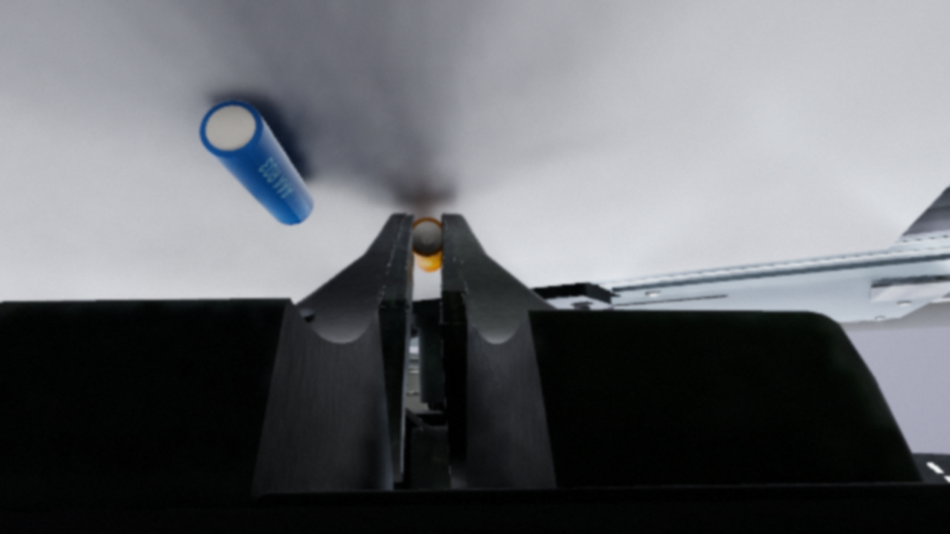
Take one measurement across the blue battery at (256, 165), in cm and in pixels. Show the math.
Physical size ≈ 1.0 cm
Edge pixels: (239, 182), (278, 144)
Size in pixels = √((278 − 239)² + (182 − 144)²) = 54 px
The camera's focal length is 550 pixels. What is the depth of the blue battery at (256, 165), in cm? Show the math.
Distance from the camera = focal length × physical size / size in pixels = 550 × 1.0 / 54 = 10.2 cm
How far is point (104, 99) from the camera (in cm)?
9.2
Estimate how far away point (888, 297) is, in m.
0.379
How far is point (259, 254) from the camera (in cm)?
21.0
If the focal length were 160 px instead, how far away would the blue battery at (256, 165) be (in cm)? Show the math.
Distance from the camera = focal length × physical size / size in pixels = 160 × 1.0 / 54 = 3.0 cm
